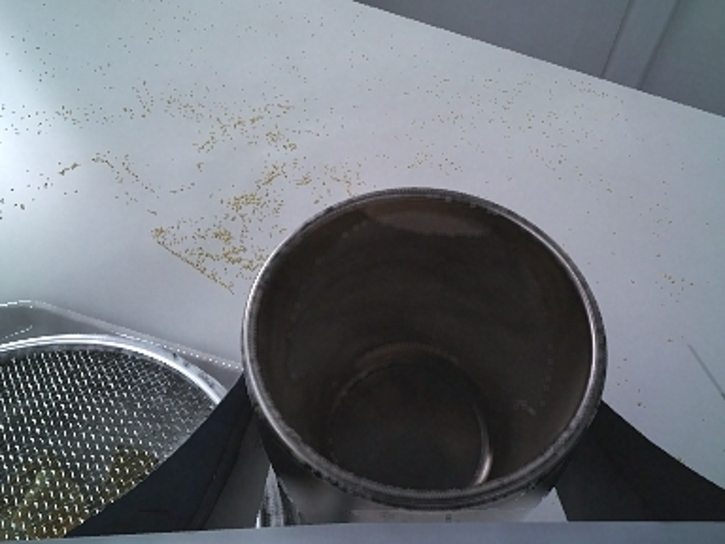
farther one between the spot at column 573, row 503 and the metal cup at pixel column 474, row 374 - the metal cup at pixel column 474, row 374
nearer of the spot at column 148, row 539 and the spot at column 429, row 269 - the spot at column 148, row 539
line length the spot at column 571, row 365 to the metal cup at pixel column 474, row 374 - 2.3 inches
